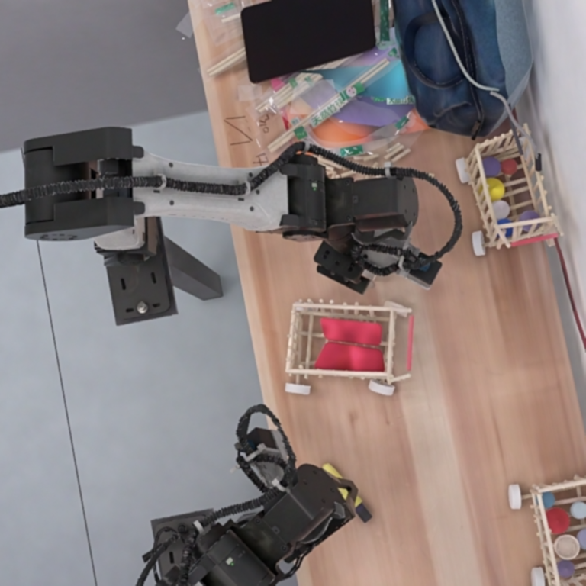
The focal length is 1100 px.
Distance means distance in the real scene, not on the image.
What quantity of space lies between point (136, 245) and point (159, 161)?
24.9 centimetres

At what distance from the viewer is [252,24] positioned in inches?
56.40

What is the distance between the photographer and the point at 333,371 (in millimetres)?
1318

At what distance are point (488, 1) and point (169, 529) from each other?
734 mm

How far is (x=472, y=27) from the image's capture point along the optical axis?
4.162ft

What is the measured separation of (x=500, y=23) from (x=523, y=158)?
191 millimetres

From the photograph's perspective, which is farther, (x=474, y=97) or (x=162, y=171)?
(x=474, y=97)

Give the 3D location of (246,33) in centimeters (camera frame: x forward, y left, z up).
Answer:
(143.2, 6.1, 33.7)

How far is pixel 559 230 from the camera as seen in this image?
1247mm

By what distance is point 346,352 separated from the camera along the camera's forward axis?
52.55 inches

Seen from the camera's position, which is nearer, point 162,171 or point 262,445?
point 162,171

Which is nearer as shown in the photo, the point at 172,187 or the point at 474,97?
the point at 172,187

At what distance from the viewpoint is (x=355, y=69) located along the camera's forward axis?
142.4cm

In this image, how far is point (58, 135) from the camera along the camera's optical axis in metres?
1.020

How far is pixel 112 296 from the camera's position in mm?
1427

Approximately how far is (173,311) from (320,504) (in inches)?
15.99

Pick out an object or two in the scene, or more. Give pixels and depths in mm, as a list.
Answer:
- coloured sheets [390, 85]: 1420 mm
- stick cart [300, 389]: 1376 mm
- packaging [352, 122]: 1414 mm
- red-topped block [370, 331]: 1336 mm

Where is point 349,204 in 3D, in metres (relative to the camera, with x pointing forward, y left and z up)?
(1.167, -0.060, 0.093)
